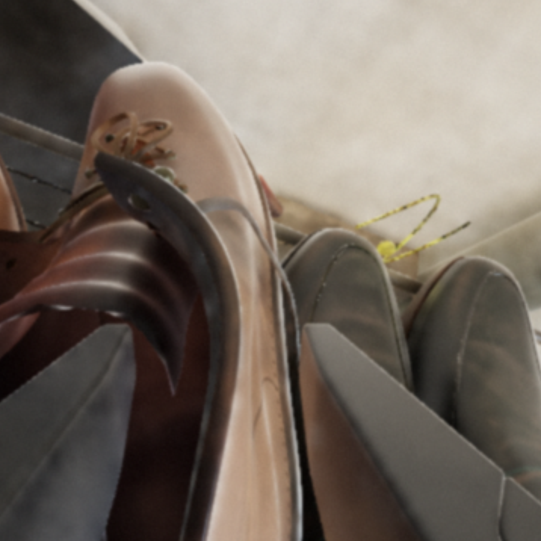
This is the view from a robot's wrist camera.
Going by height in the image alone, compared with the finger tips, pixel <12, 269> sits higher.
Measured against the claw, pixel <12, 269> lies left.
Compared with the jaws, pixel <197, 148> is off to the left.
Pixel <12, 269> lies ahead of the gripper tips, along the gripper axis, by 6 cm.
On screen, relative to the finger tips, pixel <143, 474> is lower.
